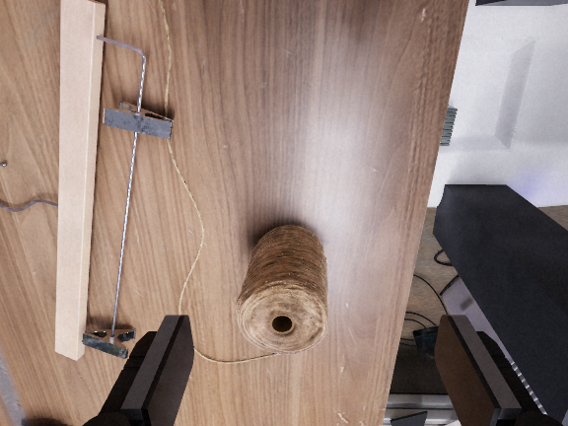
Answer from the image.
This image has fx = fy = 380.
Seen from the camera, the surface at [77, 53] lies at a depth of 28.6 cm.
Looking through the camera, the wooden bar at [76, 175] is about 32.7 cm away.
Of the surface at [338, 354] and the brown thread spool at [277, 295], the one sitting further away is the surface at [338, 354].
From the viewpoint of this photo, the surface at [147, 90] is 31.2 cm away.
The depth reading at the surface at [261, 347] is 29.0 cm.
